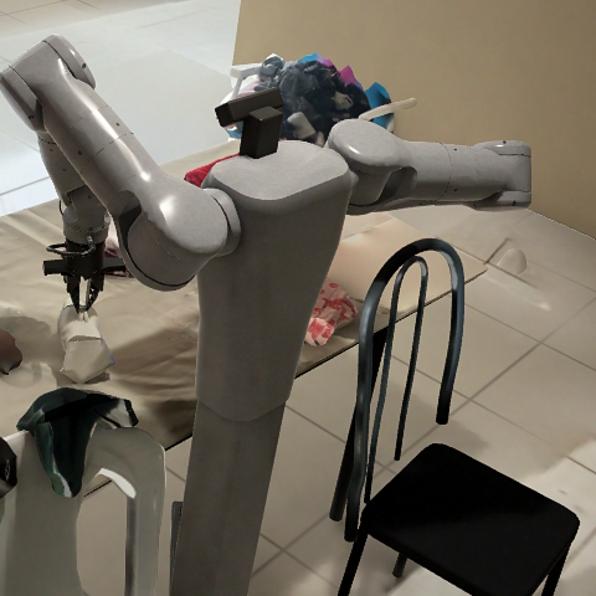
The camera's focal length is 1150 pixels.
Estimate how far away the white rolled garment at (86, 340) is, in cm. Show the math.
Physical size ≈ 7.8 cm
Edge pixels: (61, 340), (105, 340)
Apparent size = 105 - 61 = 44 px
Depth = focal length × physical size / apparent size = 1150 × 7.8 / 44 = 203.9 cm
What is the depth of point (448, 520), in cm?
233.3
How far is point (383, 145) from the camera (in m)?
1.753
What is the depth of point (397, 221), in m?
2.672
